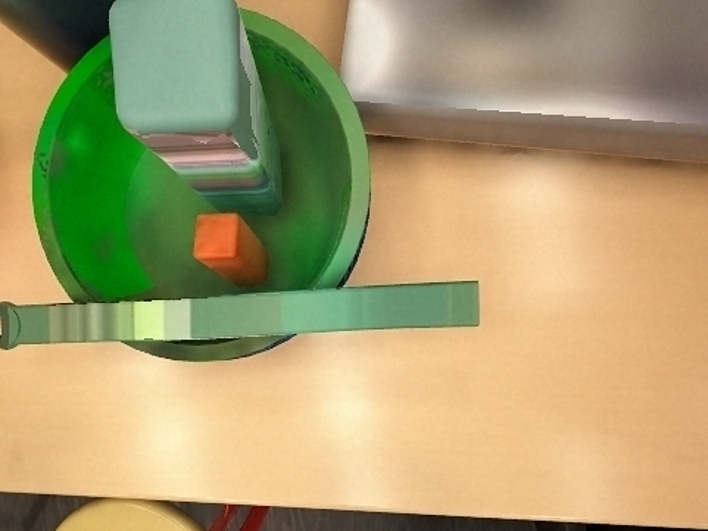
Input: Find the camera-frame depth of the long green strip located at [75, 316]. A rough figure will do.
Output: 12cm.
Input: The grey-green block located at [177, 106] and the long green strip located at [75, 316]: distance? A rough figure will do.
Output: 10cm.
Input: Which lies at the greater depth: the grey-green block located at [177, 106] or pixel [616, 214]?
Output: Pixel [616, 214].
